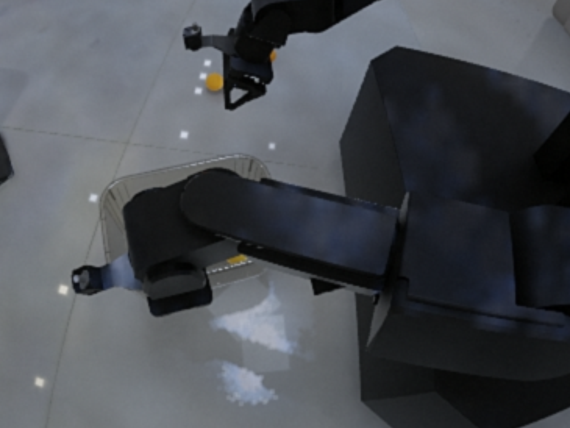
- the surface at [491, 233] distance from the surface at [562, 350]: 9.6 centimetres.
- the surface at [491, 233]-the surface at [497, 74] closer to camera: The surface at [491, 233].
- the surface at [171, 235] vs the surface at [350, 13] nearer camera: The surface at [171, 235].
